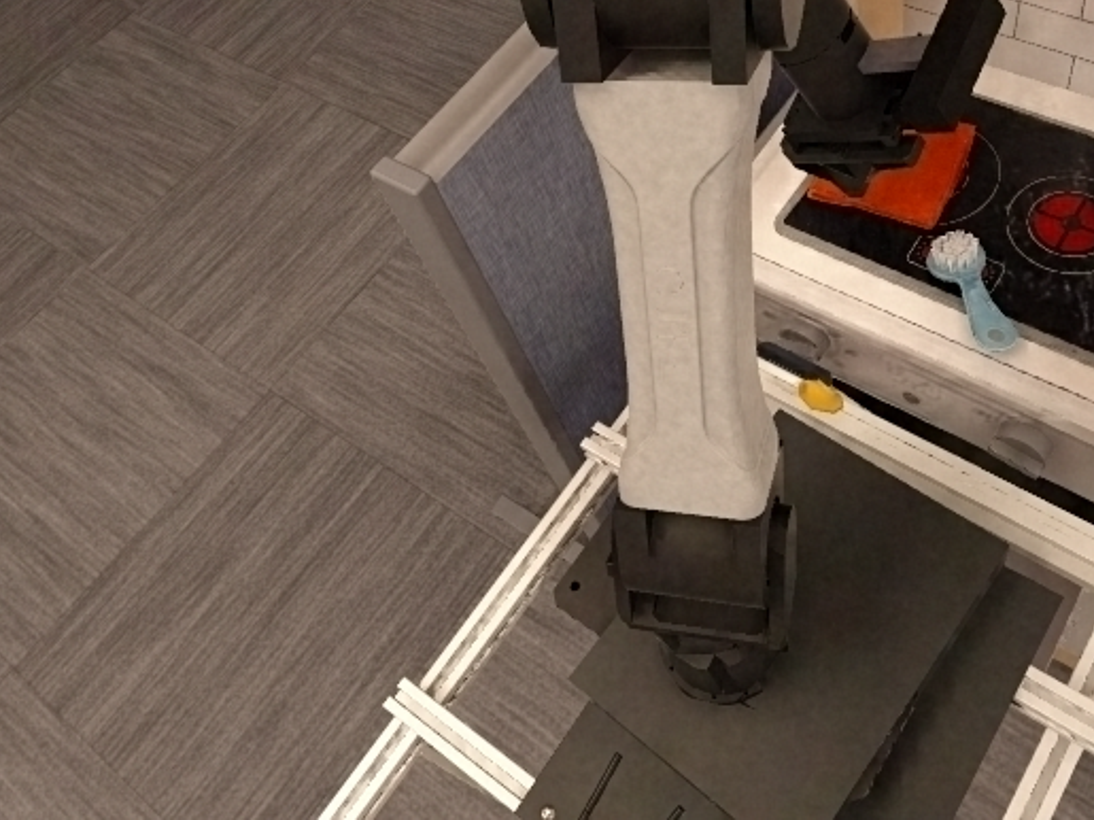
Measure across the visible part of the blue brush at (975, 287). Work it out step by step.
True size: about 9.4 cm
Edge pixels: (940, 236), (1013, 343)
Apparent size = sqrt((1013 - 940)^2 + (343 - 236)^2) = 130 px
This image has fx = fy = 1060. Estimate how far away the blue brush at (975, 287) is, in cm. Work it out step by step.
Depth = focal length * true size / apparent size = 1060 * 9.4 / 130 = 76.6 cm
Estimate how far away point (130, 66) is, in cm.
216.0
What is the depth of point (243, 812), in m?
1.285
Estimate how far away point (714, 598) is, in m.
0.481
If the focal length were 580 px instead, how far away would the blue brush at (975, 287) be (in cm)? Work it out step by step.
Depth = focal length * true size / apparent size = 580 * 9.4 / 130 = 41.9 cm
